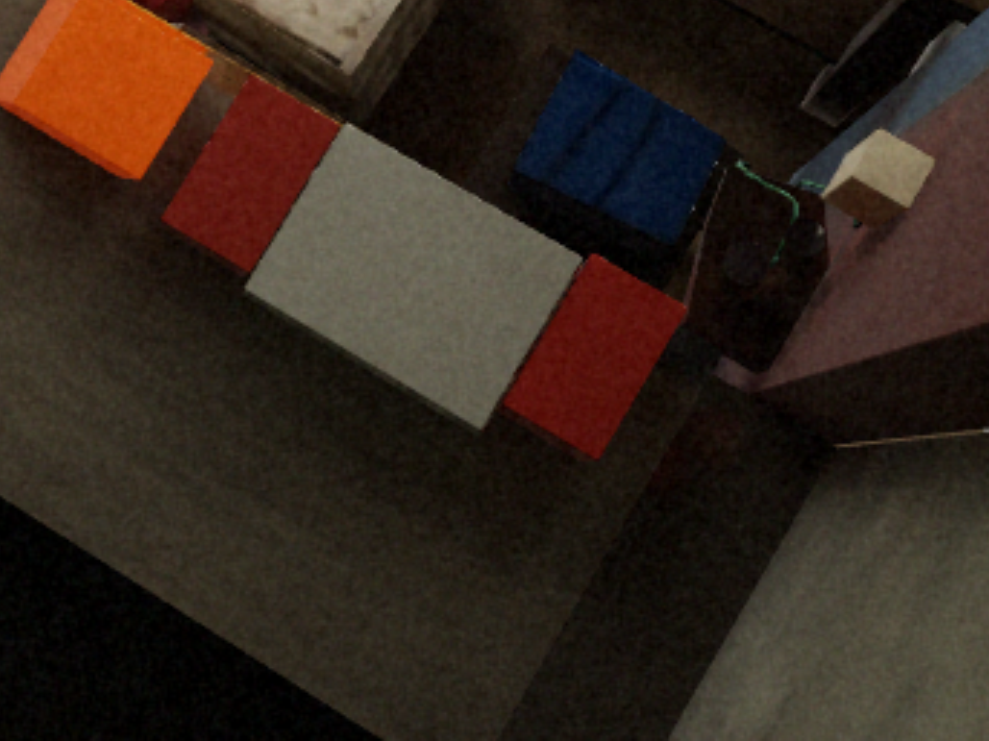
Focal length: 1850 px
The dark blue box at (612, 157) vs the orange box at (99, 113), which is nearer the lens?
the orange box
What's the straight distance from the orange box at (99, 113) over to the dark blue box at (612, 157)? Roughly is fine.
~2 ft
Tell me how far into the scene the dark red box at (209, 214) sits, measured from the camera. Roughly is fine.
~5 ft
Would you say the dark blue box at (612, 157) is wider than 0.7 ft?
no
